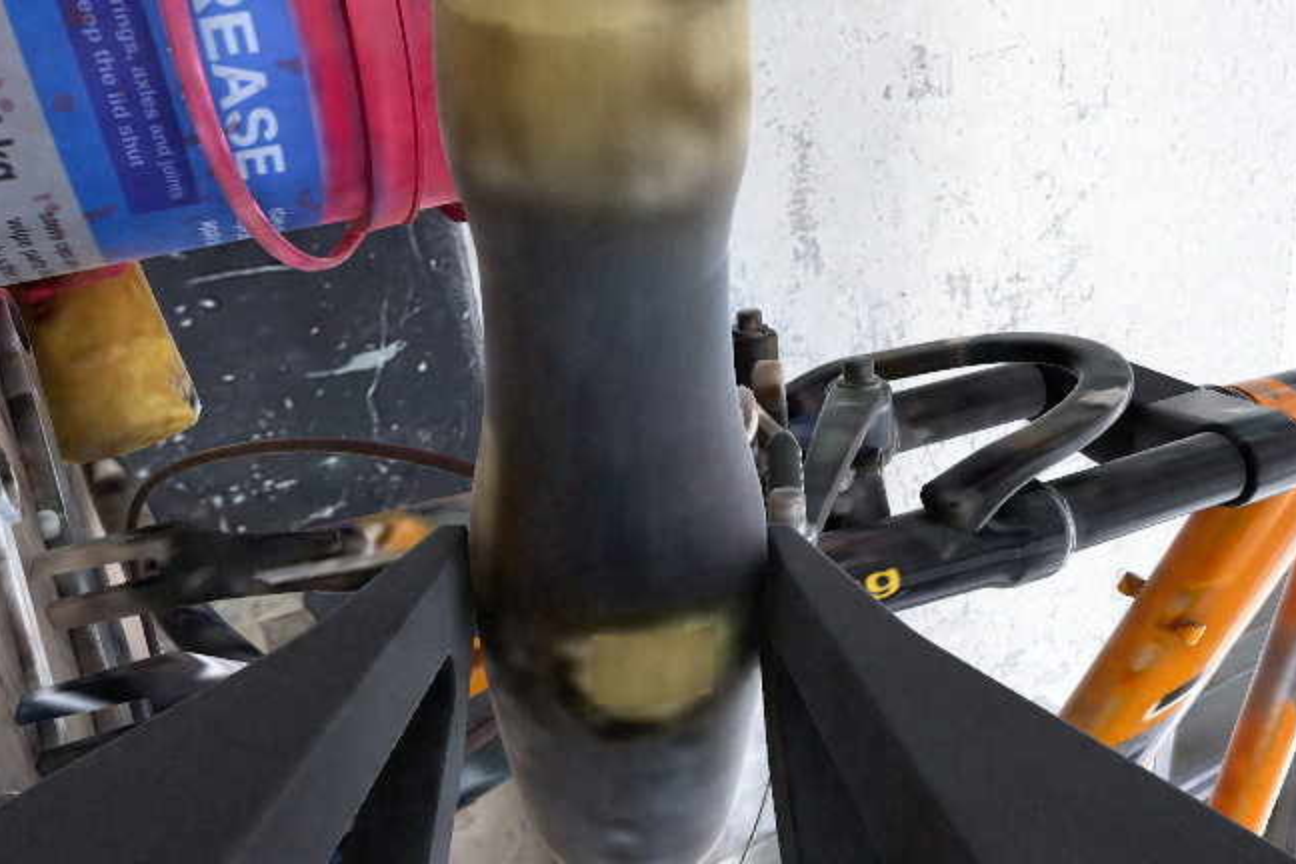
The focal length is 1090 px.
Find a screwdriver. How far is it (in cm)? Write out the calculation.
Pixel: (665, 503)
Edges: (480, 434), (743, 427)
Size in the image = √((743 - 480)² + (434 - 427)²) = 263 px
Real size ≈ 2.5 cm
Depth = focal length × real size / size in the image = 1090 × 2.5 / 263 = 10.4 cm
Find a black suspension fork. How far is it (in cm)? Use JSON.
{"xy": [1143, 431], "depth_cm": 46.1}
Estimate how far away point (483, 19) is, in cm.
7.1
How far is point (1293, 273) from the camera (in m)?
1.068
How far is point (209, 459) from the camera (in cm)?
35.2
